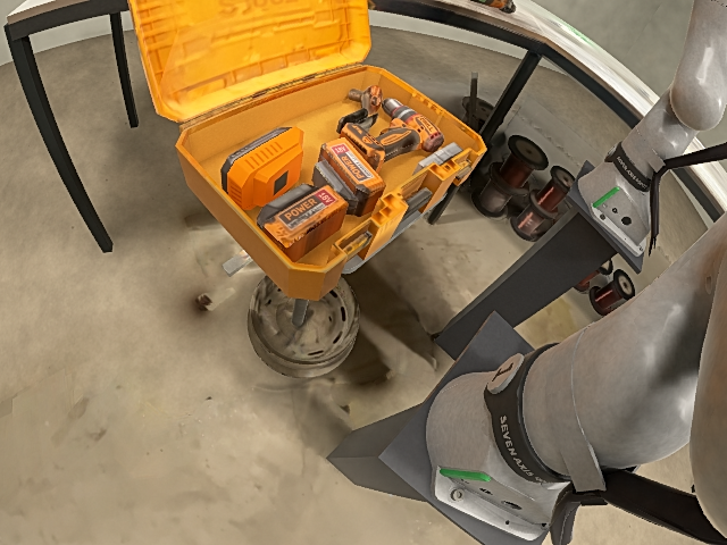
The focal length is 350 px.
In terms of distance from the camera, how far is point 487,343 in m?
0.412

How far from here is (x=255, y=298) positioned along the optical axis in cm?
115.3

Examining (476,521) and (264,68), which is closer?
(476,521)

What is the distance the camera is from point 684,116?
0.368m

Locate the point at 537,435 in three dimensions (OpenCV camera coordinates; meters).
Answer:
(0.121, 0.113, 0.207)

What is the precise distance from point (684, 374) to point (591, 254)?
687 millimetres

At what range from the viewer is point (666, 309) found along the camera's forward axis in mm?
156

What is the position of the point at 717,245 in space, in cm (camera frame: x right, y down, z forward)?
(20.0, -1.5, 12.8)

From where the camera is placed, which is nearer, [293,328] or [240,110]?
[240,110]

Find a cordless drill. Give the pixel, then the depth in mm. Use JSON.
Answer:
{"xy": [401, 140], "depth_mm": 626}

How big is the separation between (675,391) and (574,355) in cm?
7.3

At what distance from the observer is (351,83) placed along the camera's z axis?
0.707 meters

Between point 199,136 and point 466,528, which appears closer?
point 466,528

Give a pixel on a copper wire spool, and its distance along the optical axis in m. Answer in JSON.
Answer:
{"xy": [602, 301], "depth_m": 1.707}

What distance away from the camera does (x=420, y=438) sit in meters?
0.335

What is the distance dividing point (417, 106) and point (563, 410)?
0.680 metres

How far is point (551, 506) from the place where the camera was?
247 mm

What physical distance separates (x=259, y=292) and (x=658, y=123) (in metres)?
1.211

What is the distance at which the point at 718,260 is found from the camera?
4.79 inches

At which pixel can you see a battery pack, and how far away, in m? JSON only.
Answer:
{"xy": [314, 224], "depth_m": 0.452}
